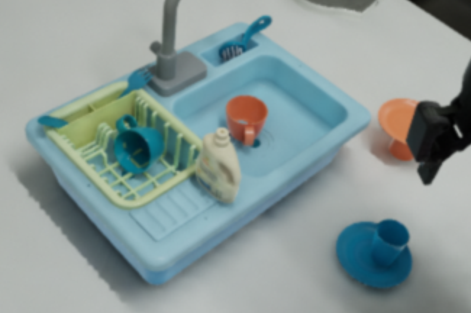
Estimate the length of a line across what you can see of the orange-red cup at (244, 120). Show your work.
Actual span ≈ 5.4 cm
Endpoints: (226, 120), (265, 120)
Apparent span = 265 − 226 = 39 px
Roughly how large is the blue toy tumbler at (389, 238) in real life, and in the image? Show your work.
Actual span ≈ 6.0 cm
Endpoints: (377, 263), (398, 221)
Apparent span = √((398 − 377)² + (263 − 221)²) = 47 px
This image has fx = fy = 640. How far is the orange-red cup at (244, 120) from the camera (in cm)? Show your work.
Depth = focal length × actual span ÷ apparent span = 640 × 5.4 ÷ 39 = 88.6 cm
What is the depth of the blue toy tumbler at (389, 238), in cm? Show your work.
Depth = focal length × actual span ÷ apparent span = 640 × 6.0 ÷ 47 = 81.7 cm
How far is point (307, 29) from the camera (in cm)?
116.9
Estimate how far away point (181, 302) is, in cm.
75.7
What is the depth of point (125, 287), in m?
0.762
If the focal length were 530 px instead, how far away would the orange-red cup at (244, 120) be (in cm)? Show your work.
Depth = focal length × actual span ÷ apparent span = 530 × 5.4 ÷ 39 = 73.4 cm
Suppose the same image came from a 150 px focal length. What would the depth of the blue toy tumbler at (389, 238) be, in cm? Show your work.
Depth = focal length × actual span ÷ apparent span = 150 × 6.0 ÷ 47 = 19.1 cm
